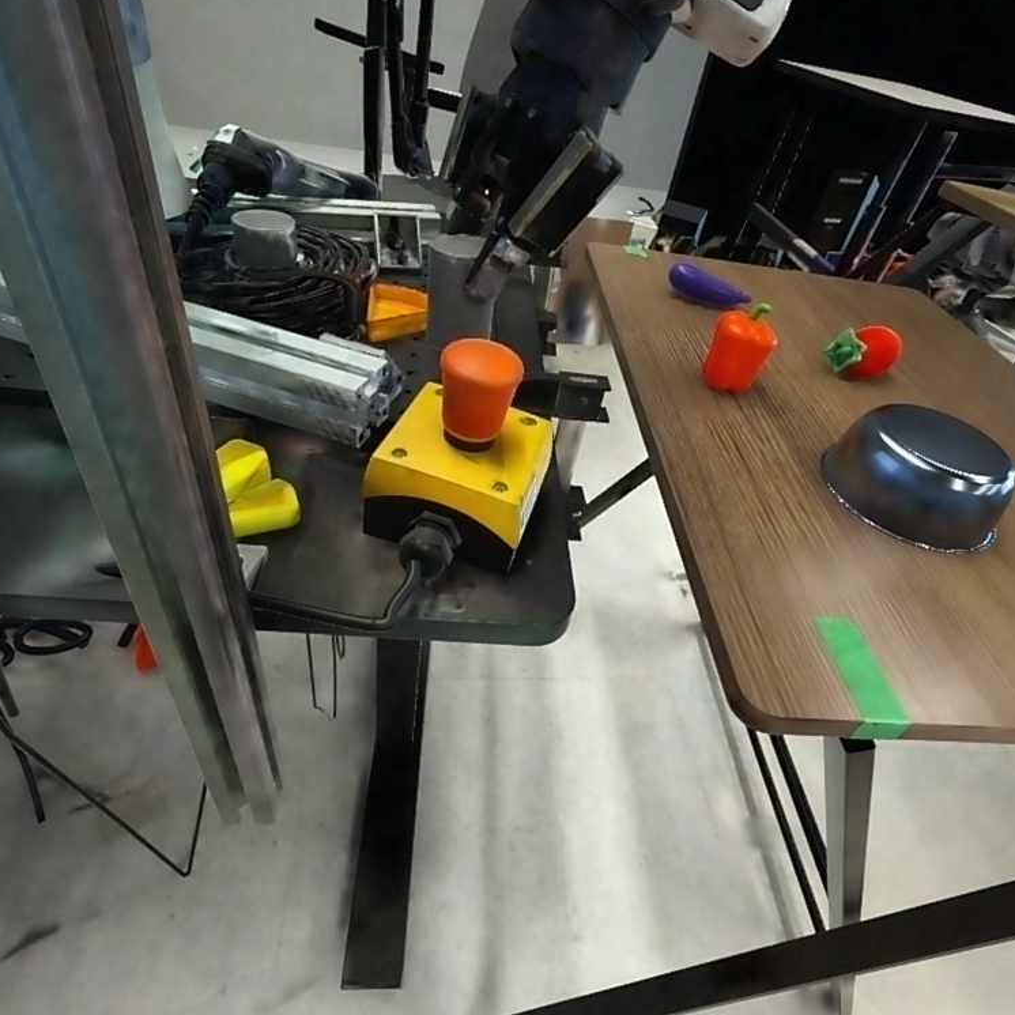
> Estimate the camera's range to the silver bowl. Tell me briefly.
Looks like 37.7 centimeters.
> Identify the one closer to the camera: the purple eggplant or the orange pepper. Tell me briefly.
The orange pepper, I think.
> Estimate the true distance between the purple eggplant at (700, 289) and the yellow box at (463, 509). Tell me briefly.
Roughly 46.0 centimeters in a straight line.
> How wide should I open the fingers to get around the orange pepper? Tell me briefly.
The orange pepper: about 4.6 centimeters.
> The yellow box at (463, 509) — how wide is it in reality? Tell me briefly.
My estimate is 7.9 centimeters.
